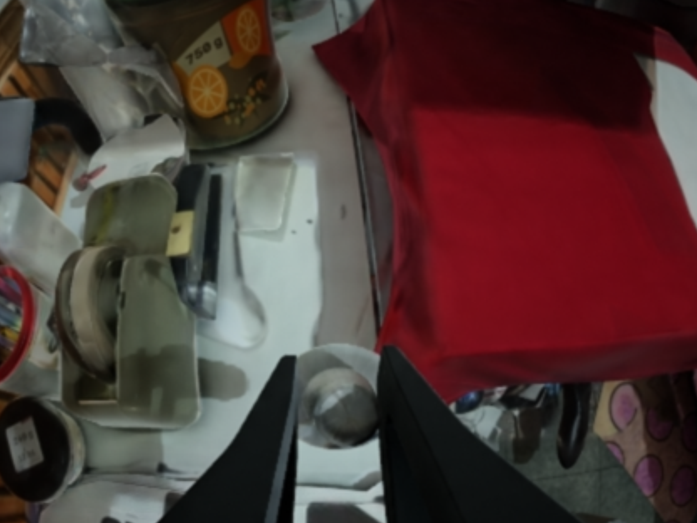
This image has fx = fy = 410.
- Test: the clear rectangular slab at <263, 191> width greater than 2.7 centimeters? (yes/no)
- Yes.
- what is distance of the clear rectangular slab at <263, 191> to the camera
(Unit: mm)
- 362 millimeters.
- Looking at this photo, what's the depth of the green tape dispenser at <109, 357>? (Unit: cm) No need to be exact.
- 22 centimeters.
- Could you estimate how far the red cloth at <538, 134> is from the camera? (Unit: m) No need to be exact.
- 0.25 meters.
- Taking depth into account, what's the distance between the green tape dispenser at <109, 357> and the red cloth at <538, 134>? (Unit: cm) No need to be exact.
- 33 centimeters.
